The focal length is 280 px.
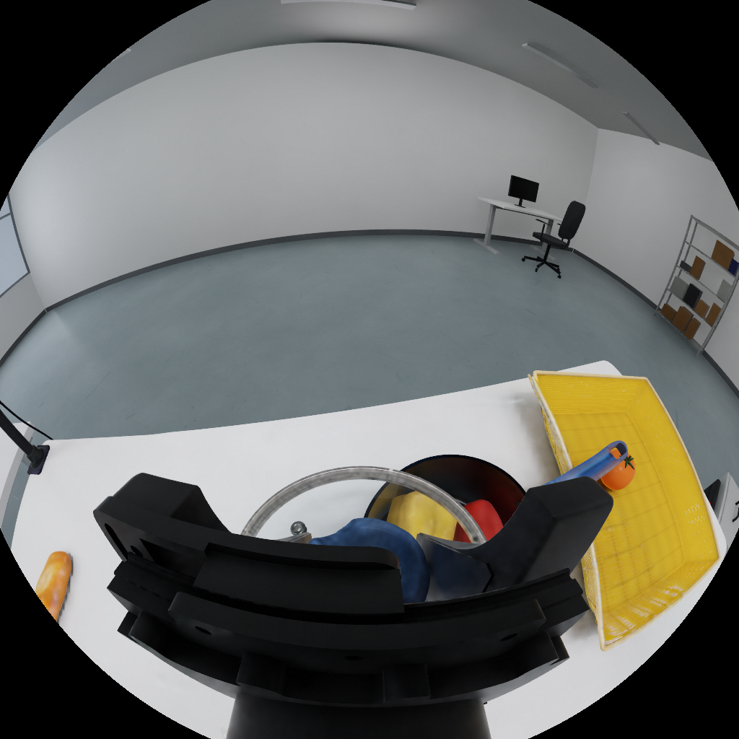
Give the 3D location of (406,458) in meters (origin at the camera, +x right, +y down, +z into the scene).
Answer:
(0.050, 0.121, 0.360)

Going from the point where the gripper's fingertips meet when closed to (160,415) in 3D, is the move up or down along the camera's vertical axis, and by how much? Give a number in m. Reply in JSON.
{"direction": "down", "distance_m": 0.168}

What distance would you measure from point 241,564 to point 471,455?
0.381m

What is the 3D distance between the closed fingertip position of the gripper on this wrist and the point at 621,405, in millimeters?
570

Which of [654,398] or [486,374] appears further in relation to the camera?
[486,374]

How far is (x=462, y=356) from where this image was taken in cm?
170.6

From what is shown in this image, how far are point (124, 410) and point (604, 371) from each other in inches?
89.67

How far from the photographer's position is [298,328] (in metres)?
1.902

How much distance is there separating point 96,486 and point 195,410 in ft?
3.856

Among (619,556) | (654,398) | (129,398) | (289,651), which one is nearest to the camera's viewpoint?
(289,651)

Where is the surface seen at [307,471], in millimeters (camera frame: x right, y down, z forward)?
(-81, 134, 341)

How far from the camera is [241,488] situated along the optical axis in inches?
12.35

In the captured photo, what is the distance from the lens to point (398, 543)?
11.6 cm

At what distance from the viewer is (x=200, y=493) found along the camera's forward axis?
0.046 metres

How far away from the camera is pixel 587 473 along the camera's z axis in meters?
0.226

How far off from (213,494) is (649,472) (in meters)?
0.710

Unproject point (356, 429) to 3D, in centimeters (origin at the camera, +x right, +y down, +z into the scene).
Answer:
(-1.8, 8.7, 39.4)

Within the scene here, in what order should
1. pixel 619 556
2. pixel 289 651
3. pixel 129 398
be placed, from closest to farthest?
1. pixel 289 651
2. pixel 619 556
3. pixel 129 398

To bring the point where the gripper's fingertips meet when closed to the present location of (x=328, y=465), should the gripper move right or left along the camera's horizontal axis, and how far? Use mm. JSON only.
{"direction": "left", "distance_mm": 50}

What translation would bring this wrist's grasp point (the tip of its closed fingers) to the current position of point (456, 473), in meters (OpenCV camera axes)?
(0.101, 0.020, 0.148)

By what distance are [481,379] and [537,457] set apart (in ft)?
4.183

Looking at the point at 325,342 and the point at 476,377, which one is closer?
the point at 476,377

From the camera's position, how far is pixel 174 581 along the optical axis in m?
0.028

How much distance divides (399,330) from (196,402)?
1.389 meters

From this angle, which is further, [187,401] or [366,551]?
[187,401]

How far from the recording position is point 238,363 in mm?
1615

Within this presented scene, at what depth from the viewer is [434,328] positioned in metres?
1.938
